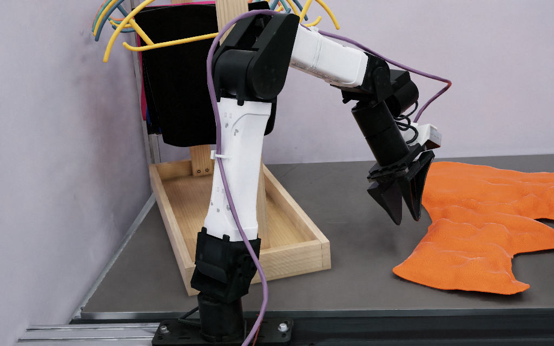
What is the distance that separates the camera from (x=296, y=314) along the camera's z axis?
1142 millimetres

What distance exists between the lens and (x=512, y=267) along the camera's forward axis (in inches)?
47.96

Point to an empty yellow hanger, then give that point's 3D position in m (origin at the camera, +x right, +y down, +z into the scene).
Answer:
(110, 43), at (-0.250, -0.195, 1.113)

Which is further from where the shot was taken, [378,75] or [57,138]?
[57,138]

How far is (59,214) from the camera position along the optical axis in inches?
50.39

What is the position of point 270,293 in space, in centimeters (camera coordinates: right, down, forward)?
(-1.1, 19.5, 119.6)

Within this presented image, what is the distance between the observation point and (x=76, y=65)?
1.398 meters

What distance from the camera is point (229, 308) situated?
1033 millimetres

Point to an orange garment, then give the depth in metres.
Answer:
[495, 207], 1.401 metres

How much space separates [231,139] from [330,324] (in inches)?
12.29

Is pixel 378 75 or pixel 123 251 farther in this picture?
pixel 123 251

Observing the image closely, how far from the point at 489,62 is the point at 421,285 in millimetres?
703

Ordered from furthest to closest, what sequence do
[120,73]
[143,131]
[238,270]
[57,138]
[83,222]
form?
[143,131] → [120,73] → [83,222] → [57,138] → [238,270]

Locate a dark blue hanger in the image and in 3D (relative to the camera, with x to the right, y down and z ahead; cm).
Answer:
[113,7], at (-28.7, -29.2, 130.1)

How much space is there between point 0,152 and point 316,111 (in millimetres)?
845

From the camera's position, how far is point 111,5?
136.4 centimetres

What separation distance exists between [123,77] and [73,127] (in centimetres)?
34.3

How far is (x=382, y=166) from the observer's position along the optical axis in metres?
1.238

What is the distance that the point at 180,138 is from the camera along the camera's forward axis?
4.448ft

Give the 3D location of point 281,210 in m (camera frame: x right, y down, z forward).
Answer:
(0.008, 0.075, 1.493)
